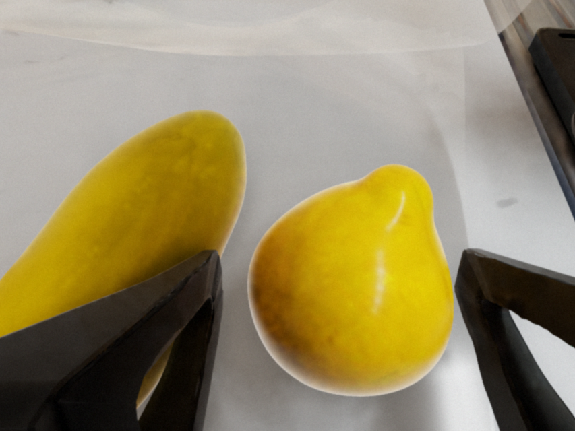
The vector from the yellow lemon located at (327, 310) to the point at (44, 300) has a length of 65 millimeters.
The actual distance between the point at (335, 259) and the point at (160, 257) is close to 48 millimeters.
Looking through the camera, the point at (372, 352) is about 78 millimeters away.
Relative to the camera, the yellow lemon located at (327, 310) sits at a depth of 79 millimeters.
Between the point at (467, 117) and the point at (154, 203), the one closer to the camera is the point at (154, 203).
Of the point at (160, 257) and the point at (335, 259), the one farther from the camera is the point at (160, 257).
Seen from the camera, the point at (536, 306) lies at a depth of 78 millimeters.
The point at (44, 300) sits 89 millimeters from the camera.
